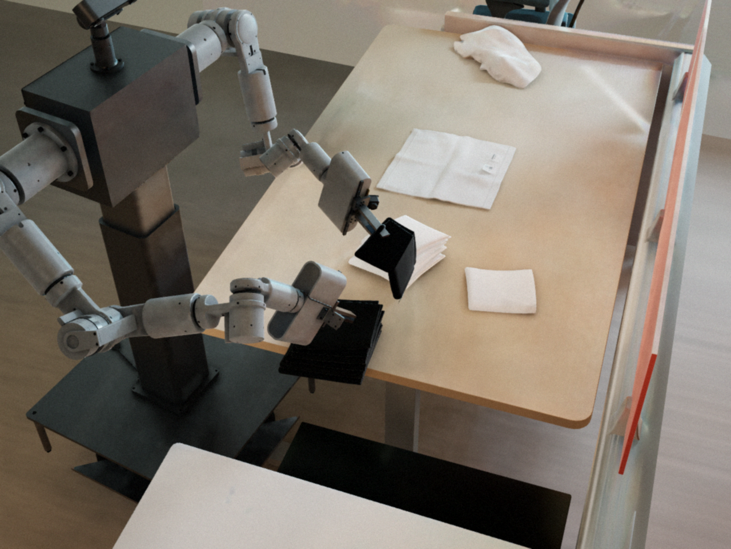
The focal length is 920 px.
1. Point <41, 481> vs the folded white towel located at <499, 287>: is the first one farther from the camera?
Yes
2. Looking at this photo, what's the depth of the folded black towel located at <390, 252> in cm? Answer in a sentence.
It's 189 centimetres away.
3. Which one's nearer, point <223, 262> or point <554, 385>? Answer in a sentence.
Point <554, 385> is in front.
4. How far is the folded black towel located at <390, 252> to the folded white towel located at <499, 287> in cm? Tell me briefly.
Straight line: 34 centimetres.
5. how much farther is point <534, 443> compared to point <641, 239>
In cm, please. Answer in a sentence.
It's 50 centimetres farther away.
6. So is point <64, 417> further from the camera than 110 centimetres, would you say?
Yes
